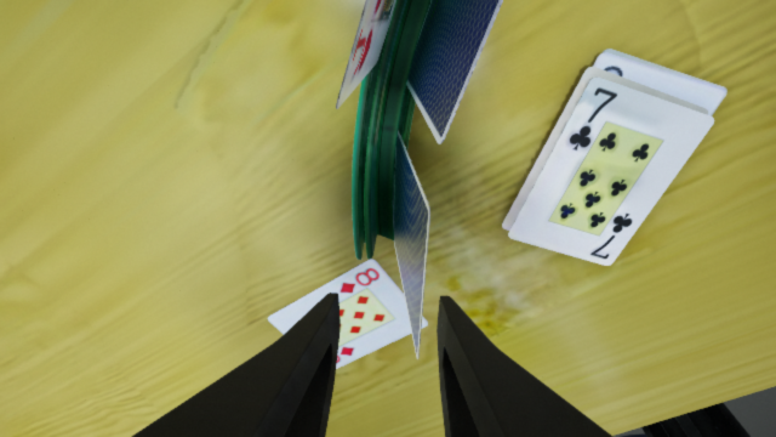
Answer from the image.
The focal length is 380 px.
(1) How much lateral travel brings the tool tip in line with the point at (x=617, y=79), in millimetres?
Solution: It comes to 99 mm to the right.
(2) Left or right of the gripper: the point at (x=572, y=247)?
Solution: I'd say right.
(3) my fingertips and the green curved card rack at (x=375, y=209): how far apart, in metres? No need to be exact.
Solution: About 0.08 m from the green curved card rack at (x=375, y=209).
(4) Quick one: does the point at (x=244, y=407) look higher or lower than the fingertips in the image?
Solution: The point at (x=244, y=407) is lower in the image.
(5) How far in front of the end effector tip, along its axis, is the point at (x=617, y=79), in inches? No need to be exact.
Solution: 4 in from the fingertips.
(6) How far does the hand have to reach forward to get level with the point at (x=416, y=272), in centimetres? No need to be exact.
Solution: Approx. 2 cm.
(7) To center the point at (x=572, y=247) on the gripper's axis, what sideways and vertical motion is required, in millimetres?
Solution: The alignment correction needed for the point at (x=572, y=247) in the gripper's own frame is 98 mm to the right and 34 mm down.
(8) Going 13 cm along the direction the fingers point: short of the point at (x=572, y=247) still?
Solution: No.
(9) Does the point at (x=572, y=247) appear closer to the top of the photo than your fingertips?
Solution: Yes.
